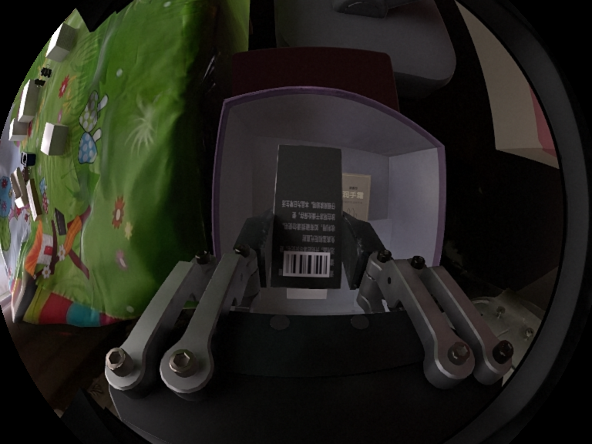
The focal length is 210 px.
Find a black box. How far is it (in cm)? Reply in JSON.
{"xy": [314, 201], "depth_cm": 11.1}
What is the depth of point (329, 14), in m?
0.367
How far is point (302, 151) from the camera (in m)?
0.116
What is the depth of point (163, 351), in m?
0.033
